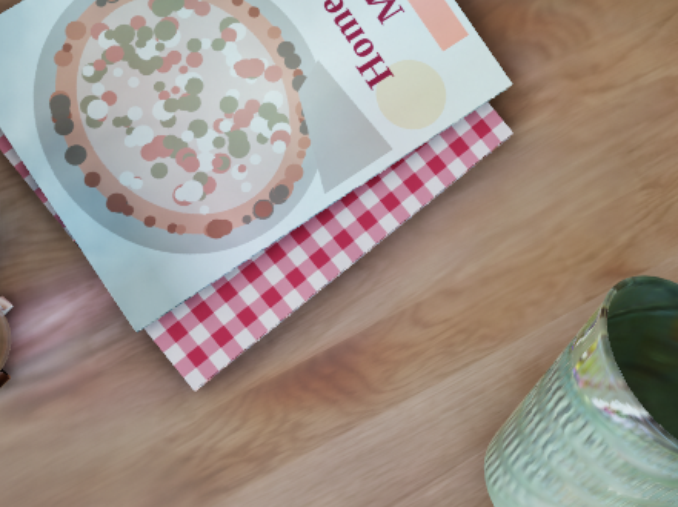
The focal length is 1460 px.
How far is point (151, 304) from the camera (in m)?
0.882
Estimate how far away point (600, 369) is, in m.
0.789
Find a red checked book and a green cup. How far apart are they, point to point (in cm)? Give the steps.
Red checked book: pixel (300, 266), depth ≈ 91.1 cm
Green cup: pixel (657, 441), depth ≈ 77.2 cm
Offset in the image plane ≈ 22.2 cm
Depth offset = 91.1 - 77.2 = 13.9 cm
Total distance = √(offset in the image plane² + depth offset²) = √(22.2² + 13.9²) = 26.2 cm
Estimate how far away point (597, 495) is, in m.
0.812
